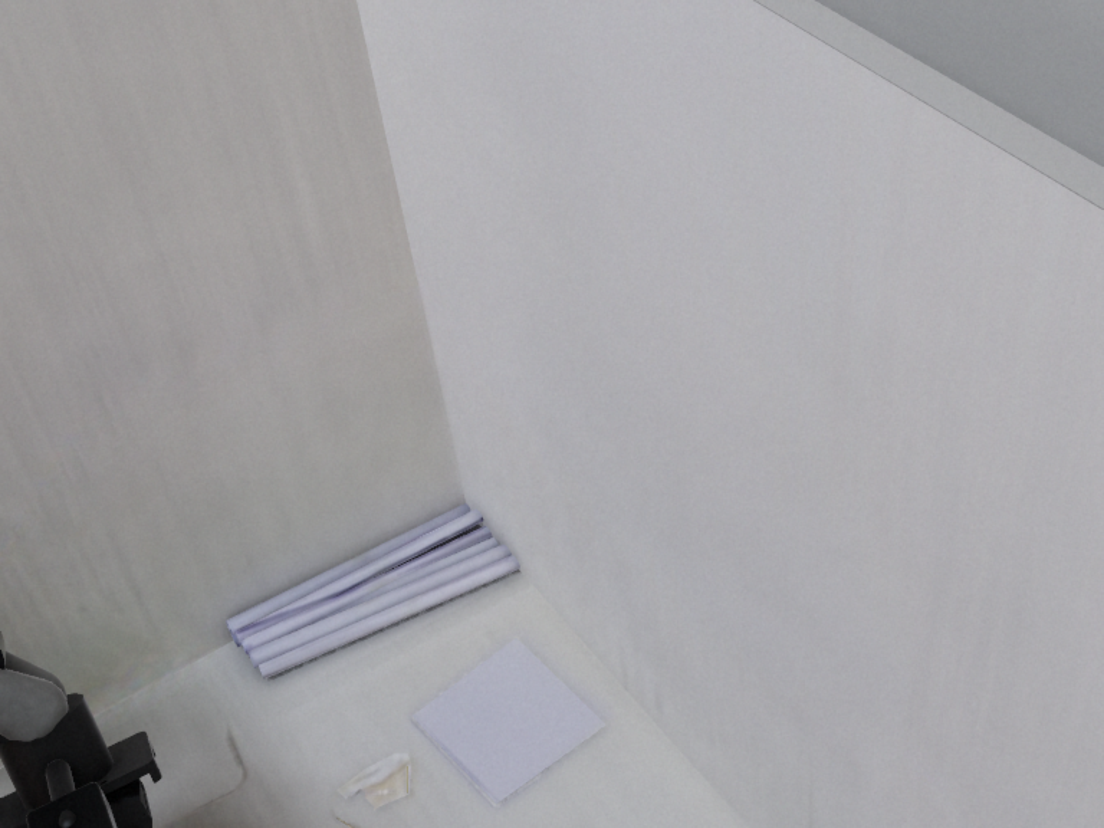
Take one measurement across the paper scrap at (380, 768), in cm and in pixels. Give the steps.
Real size ≈ 5.4 cm
Edges: (339, 793), (407, 753)
Apparent size = √((407 − 339)² + (793 − 753)²) = 79 px
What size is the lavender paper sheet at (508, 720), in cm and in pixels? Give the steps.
Real size ≈ 9.6 cm
Edges: (455, 761), (561, 681)
Apparent size = √((561 − 455)² + (761 − 681)²) = 133 px
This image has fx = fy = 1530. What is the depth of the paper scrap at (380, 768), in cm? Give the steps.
Depth = focal length × real size ÷ apparent size = 1530 × 5.4 ÷ 79 = 104.6 cm
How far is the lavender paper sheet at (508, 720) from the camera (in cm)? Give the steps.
Depth = focal length × real size ÷ apparent size = 1530 × 9.6 ÷ 133 = 110.4 cm
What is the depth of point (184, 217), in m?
0.922
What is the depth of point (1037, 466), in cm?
54.9
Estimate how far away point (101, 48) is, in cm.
83.1
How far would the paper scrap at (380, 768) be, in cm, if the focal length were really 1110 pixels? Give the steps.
Depth = focal length × real size ÷ apparent size = 1110 × 5.4 ÷ 79 = 75.9 cm
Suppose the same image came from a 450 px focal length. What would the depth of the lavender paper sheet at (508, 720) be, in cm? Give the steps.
Depth = focal length × real size ÷ apparent size = 450 × 9.6 ÷ 133 = 32.5 cm
